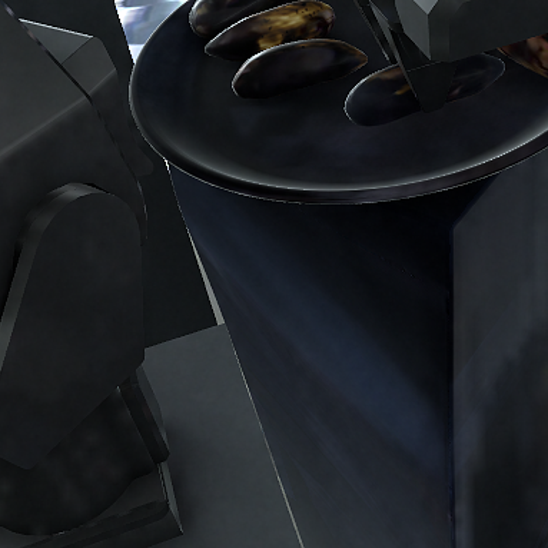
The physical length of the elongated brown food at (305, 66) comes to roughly 3.1 inches.
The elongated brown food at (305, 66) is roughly 1.0 inches across.
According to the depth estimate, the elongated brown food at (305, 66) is 19.3 inches from the camera.
